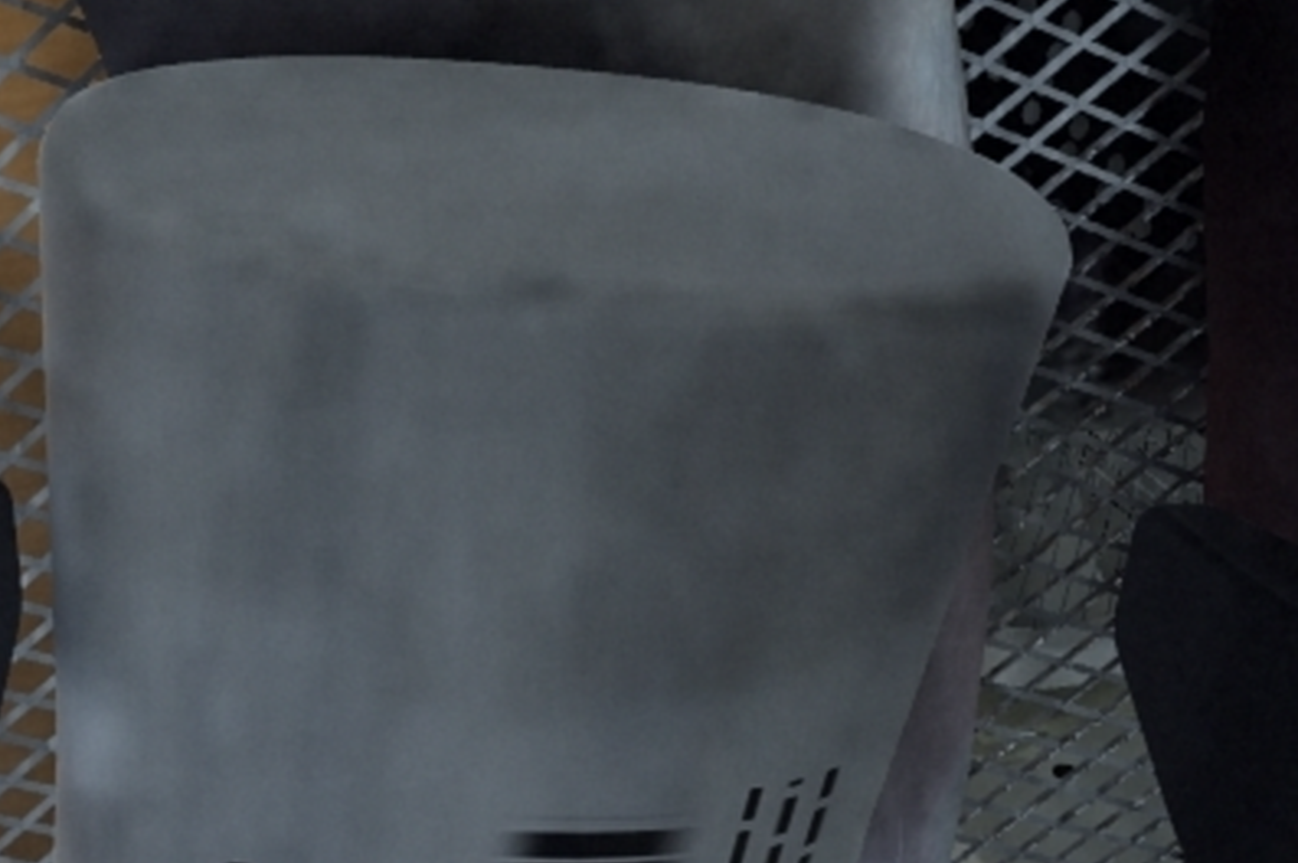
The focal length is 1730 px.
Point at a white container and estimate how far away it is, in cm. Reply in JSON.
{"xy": [567, 531], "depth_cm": 9.1}
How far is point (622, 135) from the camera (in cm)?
10.2
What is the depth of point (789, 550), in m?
0.094
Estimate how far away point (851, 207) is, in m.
0.096
